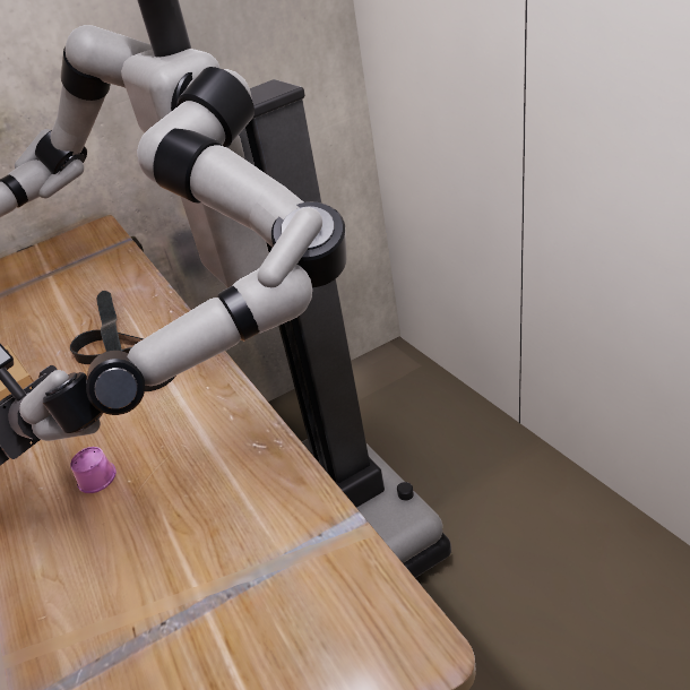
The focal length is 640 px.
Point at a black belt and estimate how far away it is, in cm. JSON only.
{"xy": [104, 304], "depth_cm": 134.8}
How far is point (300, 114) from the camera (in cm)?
109.6
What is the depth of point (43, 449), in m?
1.036
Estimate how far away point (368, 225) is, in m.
2.147
